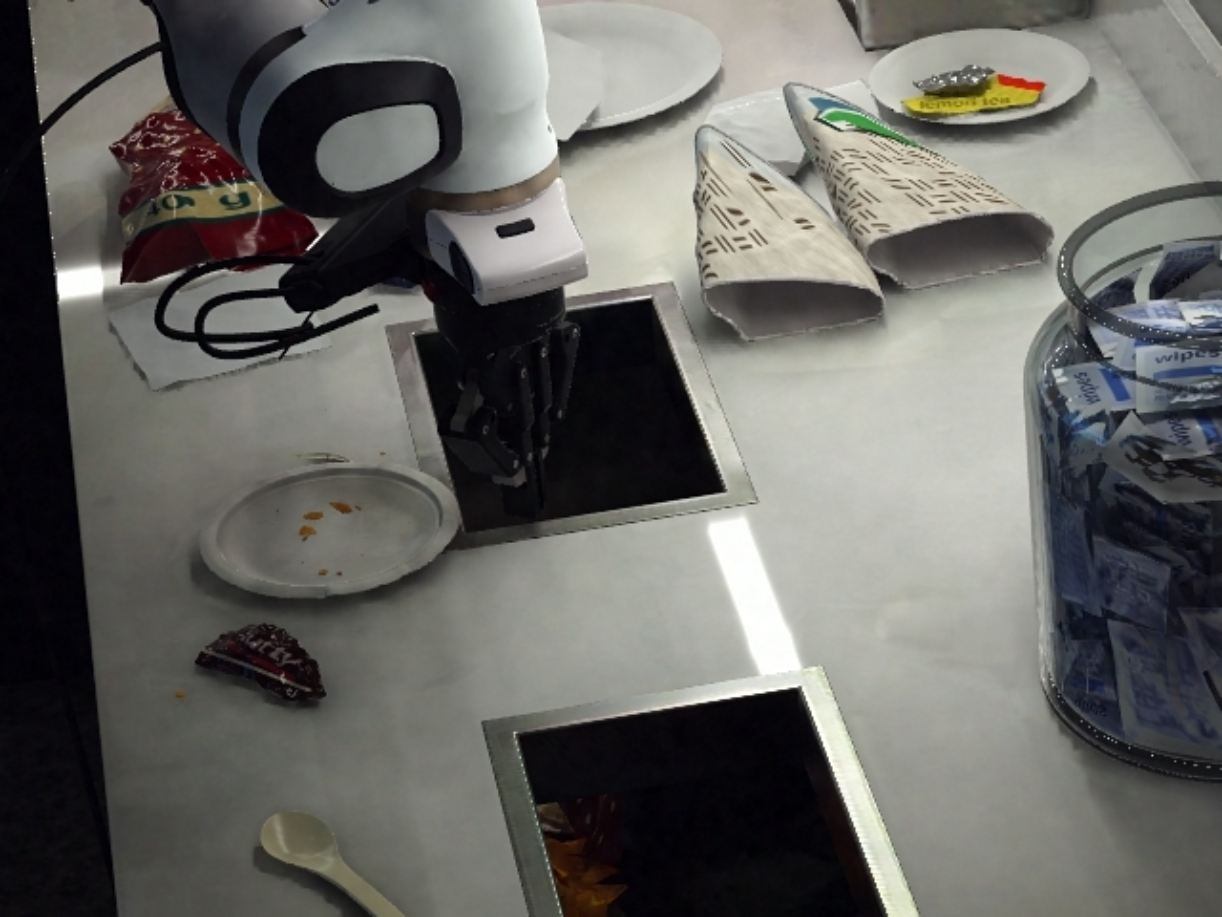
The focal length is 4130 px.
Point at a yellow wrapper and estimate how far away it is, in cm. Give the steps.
Location: (999, 86)
Endpoints: (905, 104), (1045, 85)
Span in the image = √((1045 - 905)² + (104 - 85)²) = 141 px
Physical span ≈ 9.9 cm
Distance from the camera = focal length · physical span / span in the image = 4130 · 9.9 / 141 = 290.0 cm
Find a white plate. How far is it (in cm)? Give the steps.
Location: (382, 528)
Endpoints: (202, 530), (457, 530)
Span in the image = 457 - 202 = 255 px
Physical span ≈ 15.1 cm
Distance from the camera = focal length · physical span / span in the image = 4130 · 15.1 / 255 = 244.6 cm
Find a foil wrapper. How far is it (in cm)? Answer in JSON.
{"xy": [949, 79], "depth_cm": 283.9}
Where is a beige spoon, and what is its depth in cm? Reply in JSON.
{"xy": [319, 847], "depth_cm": 212.5}
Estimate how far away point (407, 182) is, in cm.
219.9
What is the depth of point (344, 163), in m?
2.18
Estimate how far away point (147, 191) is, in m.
2.73
